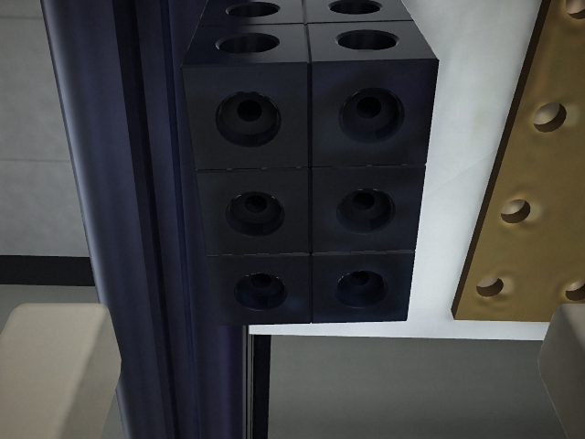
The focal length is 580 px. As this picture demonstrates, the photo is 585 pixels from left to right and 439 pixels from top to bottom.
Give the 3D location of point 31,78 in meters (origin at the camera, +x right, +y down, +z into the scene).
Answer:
(-0.519, -0.281, 1.162)

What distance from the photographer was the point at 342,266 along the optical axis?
0.365 ft

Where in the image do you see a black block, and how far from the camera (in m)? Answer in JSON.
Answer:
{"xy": [340, 181], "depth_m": 0.100}

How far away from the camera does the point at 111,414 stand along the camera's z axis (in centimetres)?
106.4

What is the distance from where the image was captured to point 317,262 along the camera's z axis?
110mm

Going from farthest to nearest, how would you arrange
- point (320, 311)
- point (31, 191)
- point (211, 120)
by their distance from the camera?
1. point (31, 191)
2. point (320, 311)
3. point (211, 120)

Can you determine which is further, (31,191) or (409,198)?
(31,191)

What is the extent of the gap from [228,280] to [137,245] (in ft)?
0.21

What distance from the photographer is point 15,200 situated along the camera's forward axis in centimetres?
132.7

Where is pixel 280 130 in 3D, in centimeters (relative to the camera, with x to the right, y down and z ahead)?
(-0.2, -1.4, 9.5)

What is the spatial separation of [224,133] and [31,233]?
1.42 metres

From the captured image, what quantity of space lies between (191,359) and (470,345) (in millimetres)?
1140

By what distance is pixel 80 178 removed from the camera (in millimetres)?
154

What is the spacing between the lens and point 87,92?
0.14 meters

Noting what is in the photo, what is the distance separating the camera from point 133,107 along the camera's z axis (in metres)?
0.14

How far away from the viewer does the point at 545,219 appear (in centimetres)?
15.0

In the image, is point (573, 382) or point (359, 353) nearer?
point (573, 382)

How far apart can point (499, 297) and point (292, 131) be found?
0.10m
